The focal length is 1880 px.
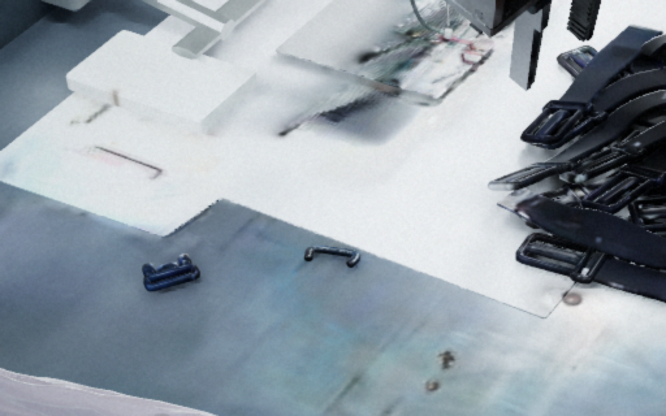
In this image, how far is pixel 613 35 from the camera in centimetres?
109.7

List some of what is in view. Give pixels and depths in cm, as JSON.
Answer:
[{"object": "strap", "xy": [618, 232], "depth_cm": 93.2}]

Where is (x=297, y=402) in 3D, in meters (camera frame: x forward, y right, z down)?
(0.878, -0.017, 0.091)

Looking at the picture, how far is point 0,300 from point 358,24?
0.292 m

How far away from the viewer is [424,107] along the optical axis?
3.462 feet

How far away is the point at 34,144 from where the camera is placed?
1056mm

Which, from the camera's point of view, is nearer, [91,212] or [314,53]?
[91,212]

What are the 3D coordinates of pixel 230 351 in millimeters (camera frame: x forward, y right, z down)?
(910, -49, 70)

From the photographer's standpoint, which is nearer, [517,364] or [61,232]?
[517,364]

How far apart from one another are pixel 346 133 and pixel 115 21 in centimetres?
19.5

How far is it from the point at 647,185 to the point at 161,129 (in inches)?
10.98

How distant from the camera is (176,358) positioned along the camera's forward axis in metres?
0.909

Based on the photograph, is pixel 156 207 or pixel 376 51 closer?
pixel 156 207

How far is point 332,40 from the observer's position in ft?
3.625

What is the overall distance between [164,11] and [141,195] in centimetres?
15.4

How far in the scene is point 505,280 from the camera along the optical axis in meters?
0.933

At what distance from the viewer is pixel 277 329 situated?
0.920 metres

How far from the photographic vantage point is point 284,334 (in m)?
0.916
